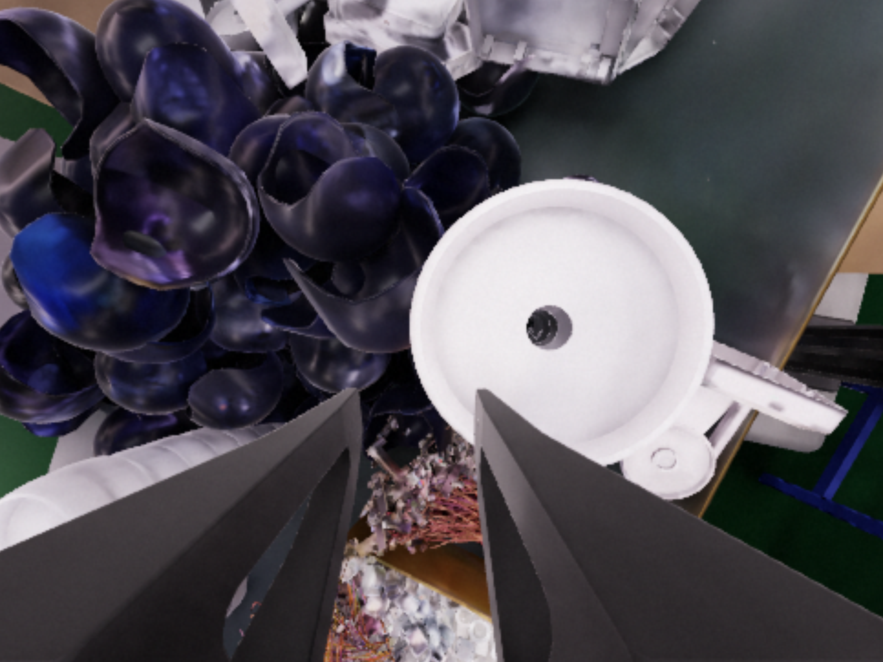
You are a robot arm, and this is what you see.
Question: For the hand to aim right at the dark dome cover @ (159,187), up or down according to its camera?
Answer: Up.

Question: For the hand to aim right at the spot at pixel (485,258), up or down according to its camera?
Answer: Up.

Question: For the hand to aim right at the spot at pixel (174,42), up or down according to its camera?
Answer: Up.

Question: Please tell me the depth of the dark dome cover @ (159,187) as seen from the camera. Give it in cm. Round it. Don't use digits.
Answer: Thirty-one centimetres.

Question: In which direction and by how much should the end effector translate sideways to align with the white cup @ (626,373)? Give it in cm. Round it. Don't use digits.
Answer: Seven centimetres to the right.

